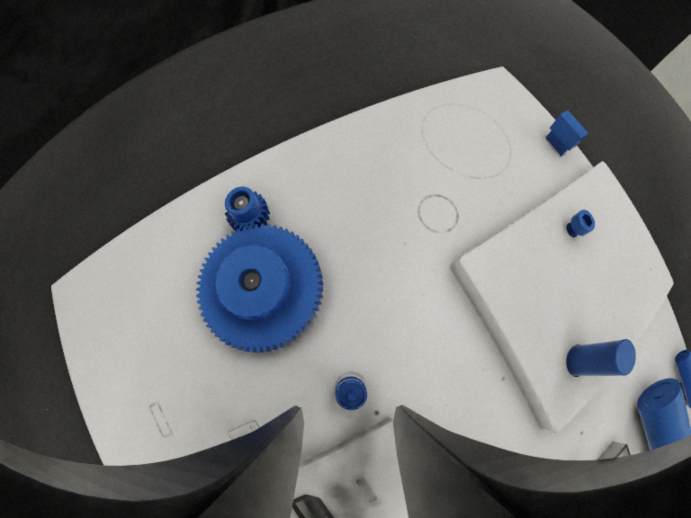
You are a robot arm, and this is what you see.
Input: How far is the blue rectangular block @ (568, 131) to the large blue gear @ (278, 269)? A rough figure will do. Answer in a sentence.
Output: The direct distance between the blue rectangular block @ (568, 131) and the large blue gear @ (278, 269) works out to 20 cm.
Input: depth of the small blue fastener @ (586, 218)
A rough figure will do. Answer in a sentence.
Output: Looking through the camera, the small blue fastener @ (586, 218) is about 14 cm away.
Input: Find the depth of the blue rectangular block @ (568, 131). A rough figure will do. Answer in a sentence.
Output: The blue rectangular block @ (568, 131) sits 16 cm from the camera.
